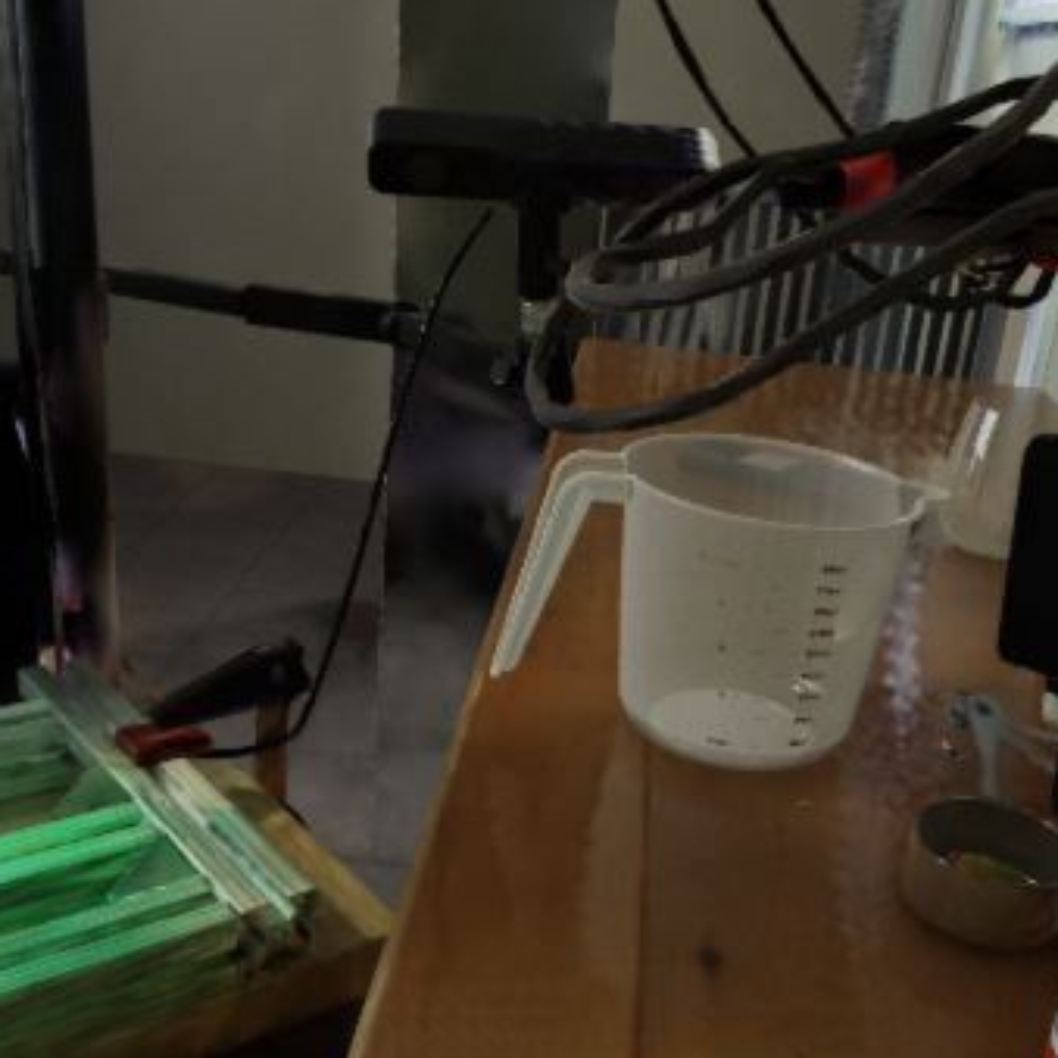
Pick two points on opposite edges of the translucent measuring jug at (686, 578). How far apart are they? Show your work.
True size ≈ 15.0 cm
Edges: (537, 527), (876, 645)
Size in the image = √((876 − 537)² + (645 − 527)²) = 359 px
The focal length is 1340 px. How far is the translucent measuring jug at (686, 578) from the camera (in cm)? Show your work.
Distance from the camera = focal length × true size ÷ size in the image = 1340 × 15.0 ÷ 359 = 56.0 cm
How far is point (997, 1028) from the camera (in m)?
0.441
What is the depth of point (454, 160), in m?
0.655
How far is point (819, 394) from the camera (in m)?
1.313
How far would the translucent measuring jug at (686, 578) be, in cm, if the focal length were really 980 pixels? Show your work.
Distance from the camera = focal length × true size ÷ size in the image = 980 × 15.0 ÷ 359 = 40.9 cm
